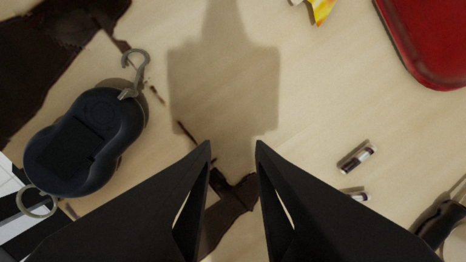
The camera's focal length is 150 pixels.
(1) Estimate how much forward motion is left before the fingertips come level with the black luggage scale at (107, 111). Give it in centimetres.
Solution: 2.9 centimetres.
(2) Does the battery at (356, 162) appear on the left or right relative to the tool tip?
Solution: Right.
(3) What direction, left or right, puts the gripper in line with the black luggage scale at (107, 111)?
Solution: Left.
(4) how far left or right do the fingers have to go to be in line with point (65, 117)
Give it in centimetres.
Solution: Left by 13.5 centimetres.
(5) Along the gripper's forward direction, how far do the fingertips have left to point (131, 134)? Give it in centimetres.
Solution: 2.6 centimetres.
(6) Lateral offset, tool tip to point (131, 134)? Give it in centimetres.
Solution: Left by 8.8 centimetres.
